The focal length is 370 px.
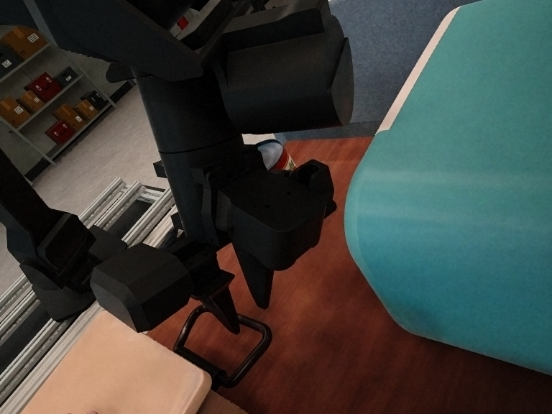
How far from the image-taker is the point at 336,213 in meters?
0.41

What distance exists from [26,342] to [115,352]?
0.46m

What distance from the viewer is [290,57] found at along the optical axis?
0.18m

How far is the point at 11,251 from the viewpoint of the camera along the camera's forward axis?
458 mm

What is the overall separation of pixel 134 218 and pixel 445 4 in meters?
0.60

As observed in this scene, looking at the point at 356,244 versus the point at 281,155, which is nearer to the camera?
the point at 356,244

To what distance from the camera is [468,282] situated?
16.9cm

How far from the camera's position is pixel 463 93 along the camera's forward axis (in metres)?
0.20

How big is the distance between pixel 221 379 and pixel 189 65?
22.6cm

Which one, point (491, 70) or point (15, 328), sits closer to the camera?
point (491, 70)

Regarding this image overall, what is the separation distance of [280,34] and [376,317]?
0.23 metres

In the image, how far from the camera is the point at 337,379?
28.8 centimetres

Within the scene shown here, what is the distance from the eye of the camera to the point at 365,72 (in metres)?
0.47

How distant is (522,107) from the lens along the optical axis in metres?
0.17

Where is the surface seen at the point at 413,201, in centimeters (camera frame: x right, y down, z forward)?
(6.3, -0.2, 17.2)

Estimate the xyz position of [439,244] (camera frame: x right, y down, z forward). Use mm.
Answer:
(72, 17, 166)

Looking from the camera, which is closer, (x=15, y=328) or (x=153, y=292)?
(x=153, y=292)
